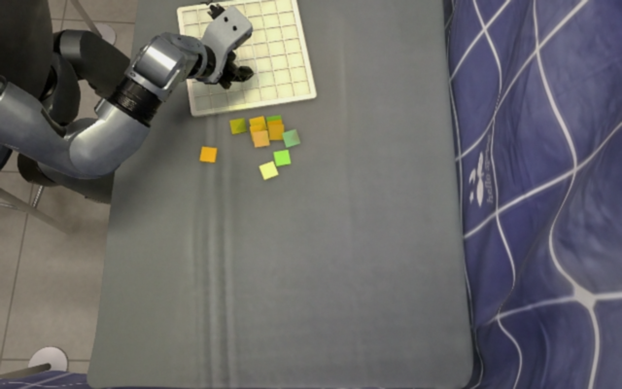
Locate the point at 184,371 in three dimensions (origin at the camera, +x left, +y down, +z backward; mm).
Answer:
(197, 274, -677)

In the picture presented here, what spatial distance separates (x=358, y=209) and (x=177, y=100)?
0.379 meters

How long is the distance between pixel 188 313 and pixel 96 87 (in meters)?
0.545

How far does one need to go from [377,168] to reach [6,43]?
564 millimetres

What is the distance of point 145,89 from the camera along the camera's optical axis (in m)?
0.541

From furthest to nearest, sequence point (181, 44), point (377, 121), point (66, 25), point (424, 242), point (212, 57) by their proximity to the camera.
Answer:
point (66, 25)
point (377, 121)
point (424, 242)
point (212, 57)
point (181, 44)

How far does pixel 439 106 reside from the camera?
0.815 meters

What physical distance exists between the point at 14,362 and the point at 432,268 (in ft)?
4.358

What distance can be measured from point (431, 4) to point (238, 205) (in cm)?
55.3

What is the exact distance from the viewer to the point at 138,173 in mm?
751

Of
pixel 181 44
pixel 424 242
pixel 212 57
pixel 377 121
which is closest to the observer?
pixel 181 44

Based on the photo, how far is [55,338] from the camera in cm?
136.2

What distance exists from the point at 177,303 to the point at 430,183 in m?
0.476

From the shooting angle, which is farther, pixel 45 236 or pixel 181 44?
pixel 45 236

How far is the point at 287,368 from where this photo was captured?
0.688 m

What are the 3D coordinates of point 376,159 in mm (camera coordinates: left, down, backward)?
(-118, -62, -782)

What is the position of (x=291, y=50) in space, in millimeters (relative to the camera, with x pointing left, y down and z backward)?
(38, -273, -823)

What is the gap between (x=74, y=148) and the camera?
51.9cm

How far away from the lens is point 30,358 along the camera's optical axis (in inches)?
52.94

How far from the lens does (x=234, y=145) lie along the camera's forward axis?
2.537 feet

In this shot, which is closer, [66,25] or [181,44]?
[181,44]

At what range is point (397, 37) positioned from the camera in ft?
2.777

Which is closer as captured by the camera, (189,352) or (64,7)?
(189,352)
